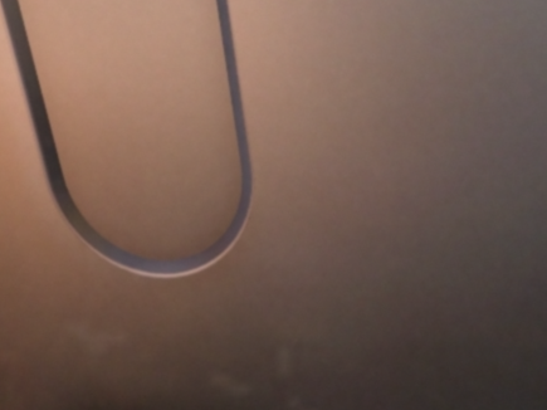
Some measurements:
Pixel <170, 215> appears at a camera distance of 8 cm.
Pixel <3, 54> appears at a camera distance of 7 cm.
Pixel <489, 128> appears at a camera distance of 6 cm.
